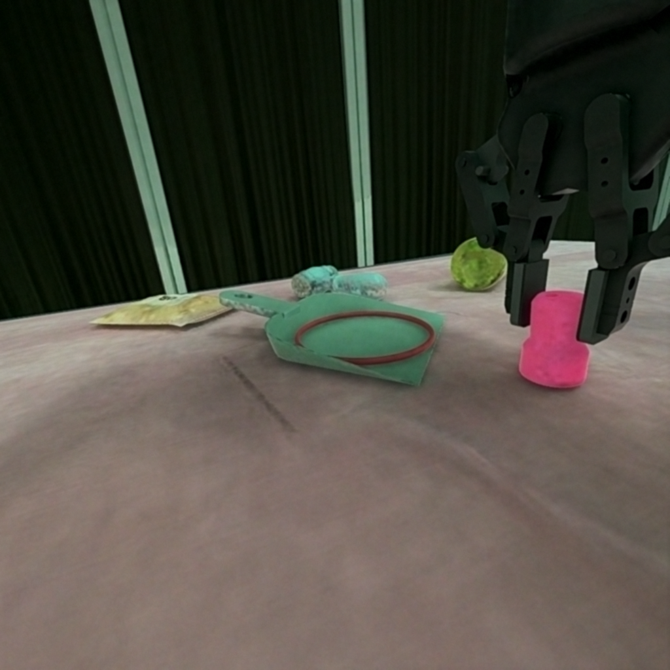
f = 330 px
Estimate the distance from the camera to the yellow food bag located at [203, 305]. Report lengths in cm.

37.7 centimetres

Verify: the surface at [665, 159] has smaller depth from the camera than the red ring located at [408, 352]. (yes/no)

no

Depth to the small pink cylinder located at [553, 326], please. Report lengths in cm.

17.4 centimetres

